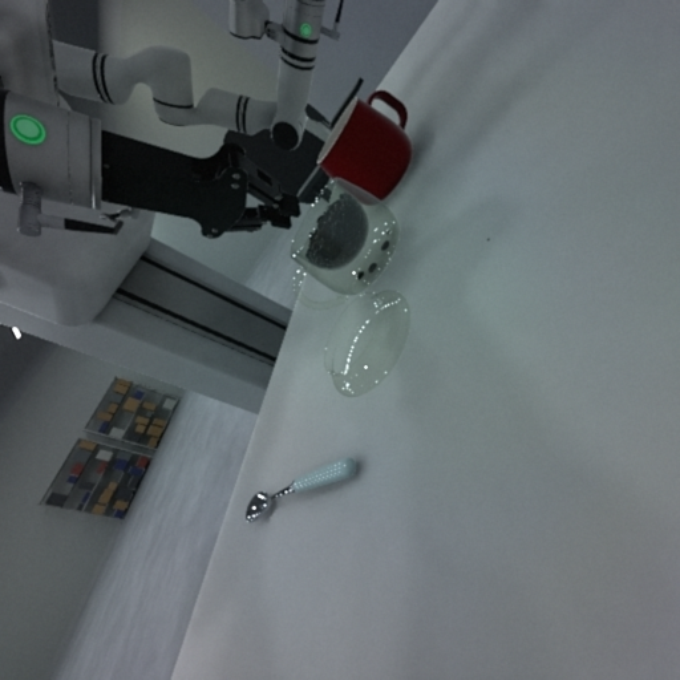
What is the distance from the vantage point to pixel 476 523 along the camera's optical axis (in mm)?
134

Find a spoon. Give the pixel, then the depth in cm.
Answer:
[339, 473], 21.1 cm

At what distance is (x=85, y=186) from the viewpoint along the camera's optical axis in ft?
0.67

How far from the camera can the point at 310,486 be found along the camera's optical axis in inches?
9.10

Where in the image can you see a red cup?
[363, 141]

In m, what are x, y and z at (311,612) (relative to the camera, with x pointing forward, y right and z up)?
(0.190, -0.017, -0.159)

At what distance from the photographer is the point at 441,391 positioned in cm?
18.2

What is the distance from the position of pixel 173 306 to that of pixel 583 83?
614 mm

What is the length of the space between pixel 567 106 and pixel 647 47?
37 mm

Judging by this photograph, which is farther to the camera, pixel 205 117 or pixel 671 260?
pixel 205 117

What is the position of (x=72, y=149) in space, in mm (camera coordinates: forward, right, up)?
(193, -159, 113)

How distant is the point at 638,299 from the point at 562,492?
0.08 metres

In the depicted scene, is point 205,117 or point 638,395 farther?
point 205,117

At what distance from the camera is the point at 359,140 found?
34.2cm

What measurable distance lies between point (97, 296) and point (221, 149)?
373 millimetres

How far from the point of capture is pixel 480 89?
12.19 inches

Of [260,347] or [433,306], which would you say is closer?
[433,306]

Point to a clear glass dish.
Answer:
[379, 343]

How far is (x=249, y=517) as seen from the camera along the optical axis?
298mm

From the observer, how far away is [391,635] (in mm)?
143
